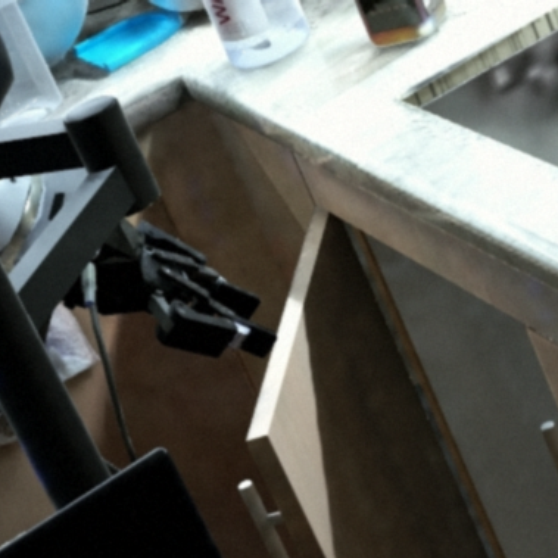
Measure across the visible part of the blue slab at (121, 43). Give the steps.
Physical span ≈ 10.4 cm
Opposite edges: (86, 61), (179, 15)
Apparent span = √((179 - 86)² + (61 - 15)²) = 104 px
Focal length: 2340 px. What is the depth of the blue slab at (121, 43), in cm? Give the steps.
Distance from the camera = focal length · physical span / apparent span = 2340 · 10.4 / 104 = 234.0 cm
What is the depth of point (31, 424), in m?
1.227
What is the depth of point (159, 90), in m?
2.202
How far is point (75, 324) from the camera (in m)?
2.242
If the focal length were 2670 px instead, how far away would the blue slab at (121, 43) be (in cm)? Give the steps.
Distance from the camera = focal length · physical span / apparent span = 2670 · 10.4 / 104 = 267.0 cm
